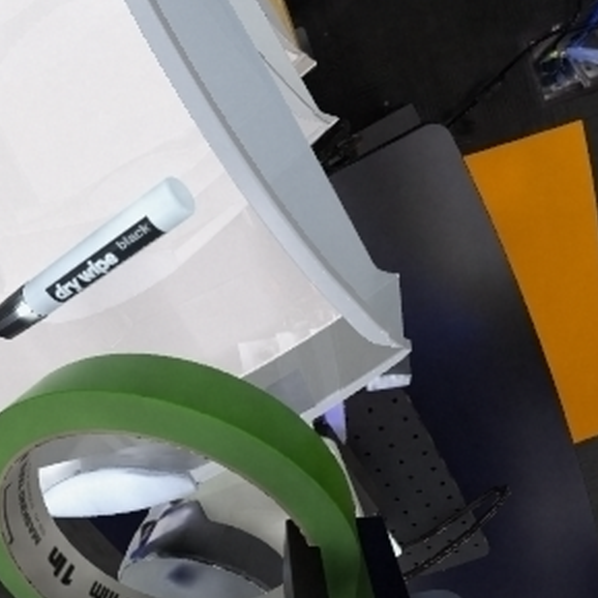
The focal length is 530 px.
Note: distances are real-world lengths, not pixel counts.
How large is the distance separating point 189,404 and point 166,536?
0.270 m

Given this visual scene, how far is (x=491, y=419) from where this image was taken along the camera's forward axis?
0.500 metres

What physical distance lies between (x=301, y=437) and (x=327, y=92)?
3.412 ft

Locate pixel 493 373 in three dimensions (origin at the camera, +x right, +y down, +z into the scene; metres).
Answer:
(0.181, 0.075, 0.477)

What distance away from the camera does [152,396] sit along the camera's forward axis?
10.4 centimetres

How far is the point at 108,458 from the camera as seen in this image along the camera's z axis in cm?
18.7

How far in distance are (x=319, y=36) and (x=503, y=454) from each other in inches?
34.32

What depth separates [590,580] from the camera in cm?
62.0

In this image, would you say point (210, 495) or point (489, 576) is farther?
point (489, 576)

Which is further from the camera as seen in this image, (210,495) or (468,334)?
(468,334)

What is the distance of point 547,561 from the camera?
600 millimetres

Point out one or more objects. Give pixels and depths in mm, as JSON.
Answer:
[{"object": "green tape roll", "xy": [230, 421], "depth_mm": 106}]

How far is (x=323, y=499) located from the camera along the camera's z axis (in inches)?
4.32

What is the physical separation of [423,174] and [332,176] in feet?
0.239

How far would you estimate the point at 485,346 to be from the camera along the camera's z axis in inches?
18.31

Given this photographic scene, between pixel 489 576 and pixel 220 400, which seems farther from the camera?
pixel 489 576

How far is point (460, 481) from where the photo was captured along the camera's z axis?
54.0 centimetres

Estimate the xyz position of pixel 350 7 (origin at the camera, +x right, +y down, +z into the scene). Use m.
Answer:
(0.117, -0.591, 0.967)
